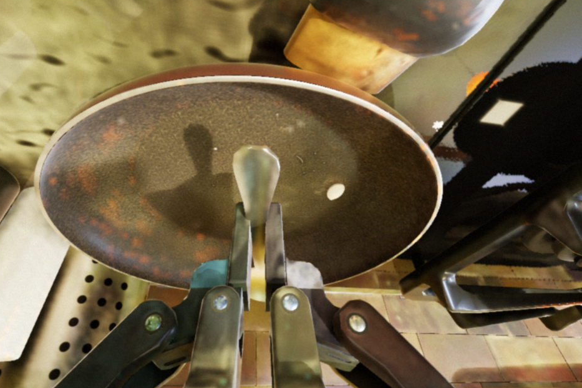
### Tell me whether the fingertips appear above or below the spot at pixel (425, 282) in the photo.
The fingertips appear above the spot at pixel (425, 282) in the photo.

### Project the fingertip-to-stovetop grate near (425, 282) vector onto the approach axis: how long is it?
1.4 inches along the approach axis.

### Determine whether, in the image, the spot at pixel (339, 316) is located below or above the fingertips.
In the image, the spot at pixel (339, 316) is below the fingertips.

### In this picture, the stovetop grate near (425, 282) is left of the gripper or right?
The answer is right.

